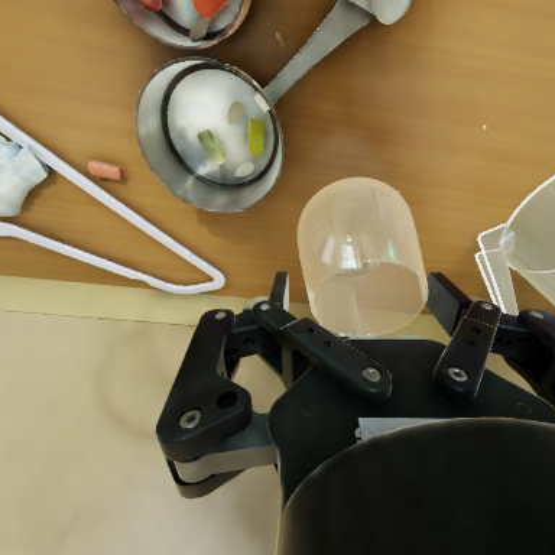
- From the wrist cam's point of view, where is the steel measuring cups at (164, 126) relative to the gripper's aim, horizontally and vertically (centimeters)? Roughly is fine. Number only. Count left and down as positive.
= [+13, -9]
- how much do we shift the wrist sideways to center the fingers on the pale green chunk at (213, 143)
Use centimeters. Roughly is fine. Number only. Count left as positive.
= +10
- What depth does the camera see the pale green chunk at (213, 143) at (centimeters)? Roughly is fine. Number only.
= 18
- How do I reposition the tool tip sideways and up or down so it's aimed at the pinkish-orange chunk at (100, 169) (centimeters)? Roughly is fine. Number only. Positive means left and down.
= [+19, -6]
- Does point (132, 318) appear on the left or right relative to the tool tip?
= left
